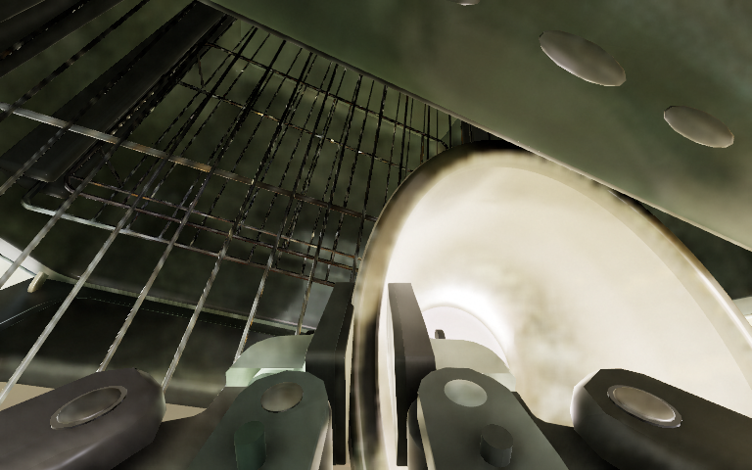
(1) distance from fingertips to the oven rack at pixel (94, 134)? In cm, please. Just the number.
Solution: 21.3
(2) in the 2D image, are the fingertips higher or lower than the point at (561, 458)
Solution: higher
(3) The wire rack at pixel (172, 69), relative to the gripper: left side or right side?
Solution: left
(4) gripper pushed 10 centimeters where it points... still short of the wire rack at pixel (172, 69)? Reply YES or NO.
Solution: YES
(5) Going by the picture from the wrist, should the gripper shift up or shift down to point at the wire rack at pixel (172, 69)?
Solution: up
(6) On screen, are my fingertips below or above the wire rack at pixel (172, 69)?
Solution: below
